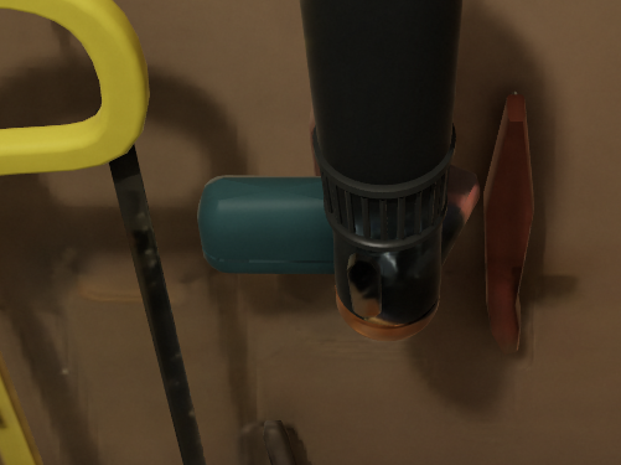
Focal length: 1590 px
> Pick the farther one: the yellow hacksaw at x=124, y=122 or the surface at x=573, y=184. Answer in a sentence.
The more distant is the surface at x=573, y=184.
> Pick the farther one: the surface at x=192, y=423 or the surface at x=86, y=151. Answer in a sentence.
The more distant is the surface at x=192, y=423.
> Pick the farther one: the surface at x=371, y=48 or the surface at x=588, y=187. Answer in a sentence.
The more distant is the surface at x=588, y=187.
> Pick the farther one: the surface at x=393, y=323 or the surface at x=98, y=368. Answer in a sentence.
The more distant is the surface at x=98, y=368.
> What distance separates the yellow hacksaw at x=124, y=122 from the surface at x=588, y=187? (Unit: inches) Tell me briefly.
Approximately 10.8 inches.
> How far are the surface at x=86, y=151 and the surface at x=573, y=184 from each other? (Unit: inches) Tell me briefly.
roughly 10.7 inches
